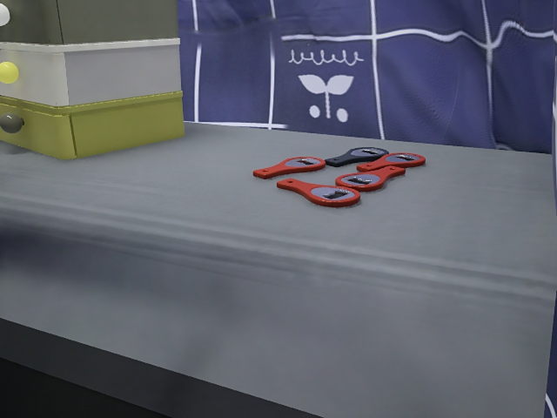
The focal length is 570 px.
Of the point at (148, 47) and the red bottle opener seen at (352, 198), which has the smaller depth?
(A) the point at (148, 47) (B) the red bottle opener seen at (352, 198)
Answer: B
Can you tell how far the point at (137, 46) is from the camera?
(A) 74.6 centimetres (B) 118.4 centimetres
Answer: A
Work out how far the black bottle opener seen at (359, 153) is from the camera's viewpoint.
(A) 320.1 centimetres (B) 70.3 centimetres (C) 32.9 centimetres (D) 150.0 centimetres
Answer: B
Range to the point at (131, 114)?
(A) 155.8 centimetres (B) 76.4 centimetres (C) 317.7 centimetres
Answer: B
